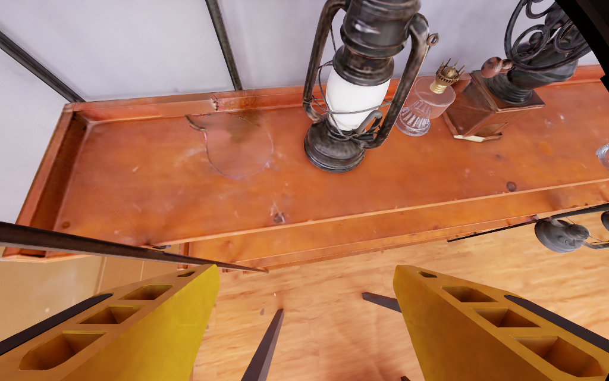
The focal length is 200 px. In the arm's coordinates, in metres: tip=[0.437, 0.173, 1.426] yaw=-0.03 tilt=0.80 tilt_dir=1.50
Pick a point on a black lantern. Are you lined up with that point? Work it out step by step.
Black lantern: pixel (355, 73)
Spot straight below the gripper: (295, 274)
Error right in the picture ≈ 0.055 m
Error up in the picture ≈ 0.195 m
Picture right, in the arm's axes = (cos(yaw), sin(yaw)) = (cos(-0.03), sin(-0.03)) = (1.000, -0.030)
Picture up, in the arm's axes = (-sin(yaw), cos(yaw)) = (0.030, 1.000)
Move = error right · picture right + error up · picture up = 0.055 · (1.000, -0.030) + 0.195 · (0.030, 1.000) = (0.061, 0.193) m
Goal = tip + move = (0.437, 0.173) + (0.061, 0.193) = (0.498, 0.366) m
Length of the move = √(0.061² + 0.193²) = 0.202 m
Lined up (within 0.02 m)? 0.202 ≥ 0.02, so no
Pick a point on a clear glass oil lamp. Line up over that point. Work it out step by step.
Clear glass oil lamp: pixel (422, 103)
Spot straight below the gripper: (295, 274)
Error right in the picture ≈ 0.201 m
Error up in the picture ≈ 0.260 m
Picture right, in the arm's axes = (cos(yaw), sin(yaw)) = (cos(-0.03), sin(-0.03)) = (1.000, -0.030)
Picture up, in the arm's axes = (-sin(yaw), cos(yaw)) = (0.030, 1.000)
Move = error right · picture right + error up · picture up = 0.201 · (1.000, -0.030) + 0.260 · (0.030, 1.000) = (0.209, 0.254) m
Goal = tip + move = (0.437, 0.173) + (0.209, 0.254) = (0.646, 0.427) m
Length of the move = √(0.209² + 0.254²) = 0.329 m
Lined up to begin with (within 0.02 m)? 0.329 ≥ 0.02, so no
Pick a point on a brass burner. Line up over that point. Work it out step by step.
Brass burner: pixel (448, 76)
Spot straight below the gripper: (295, 274)
Error right in the picture ≈ 0.221 m
Error up in the picture ≈ 0.276 m
Picture right, in the arm's axes = (cos(yaw), sin(yaw)) = (cos(-0.03), sin(-0.03)) = (1.000, -0.030)
Picture up, in the arm's axes = (-sin(yaw), cos(yaw)) = (0.030, 1.000)
Move = error right · picture right + error up · picture up = 0.221 · (1.000, -0.030) + 0.276 · (0.030, 1.000) = (0.229, 0.269) m
Goal = tip + move = (0.437, 0.173) + (0.229, 0.269) = (0.666, 0.442) m
Length of the move = √(0.229² + 0.269²) = 0.353 m
Lined up to begin with (within 0.02 m)? 0.353 ≥ 0.02, so no
